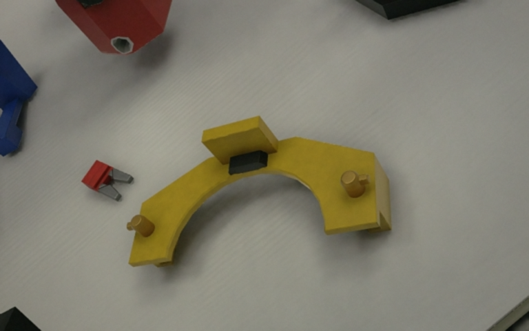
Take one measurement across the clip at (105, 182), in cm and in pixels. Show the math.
Physical size: about 1.8 cm
Edge pixels: (100, 193), (113, 167)
Size in the image = sqrt((113 - 100)^2 + (193 - 167)^2) = 29 px
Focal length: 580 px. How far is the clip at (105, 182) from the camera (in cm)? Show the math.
Distance = focal length * physical size / size in the image = 580 * 1.8 / 29 = 36.0 cm
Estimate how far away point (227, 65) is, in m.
0.365
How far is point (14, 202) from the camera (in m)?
0.390
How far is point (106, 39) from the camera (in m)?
0.374
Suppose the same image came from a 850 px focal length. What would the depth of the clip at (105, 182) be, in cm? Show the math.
Distance = focal length * physical size / size in the image = 850 * 1.8 / 29 = 52.8 cm
